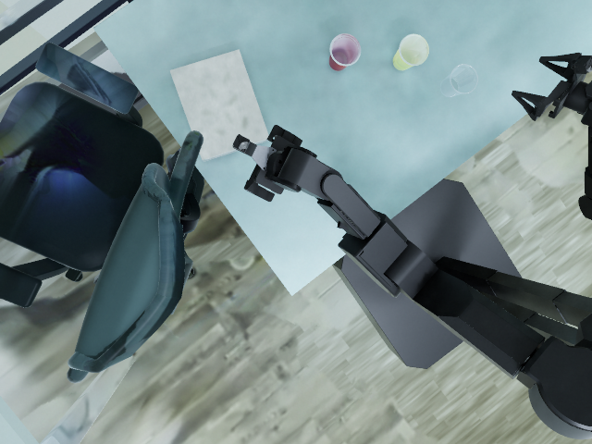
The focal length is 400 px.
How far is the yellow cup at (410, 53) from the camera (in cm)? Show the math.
Physical size: about 7.2 cm
Edge pixels: (398, 47), (425, 60)
Apparent size = sqrt((425 - 398)^2 + (60 - 47)^2) = 30 px
Depth = focal length * physical size / apparent size = 400 * 7.2 / 30 = 96.0 cm
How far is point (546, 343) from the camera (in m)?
0.65
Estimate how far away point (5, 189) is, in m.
1.21
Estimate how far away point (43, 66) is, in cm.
101.3
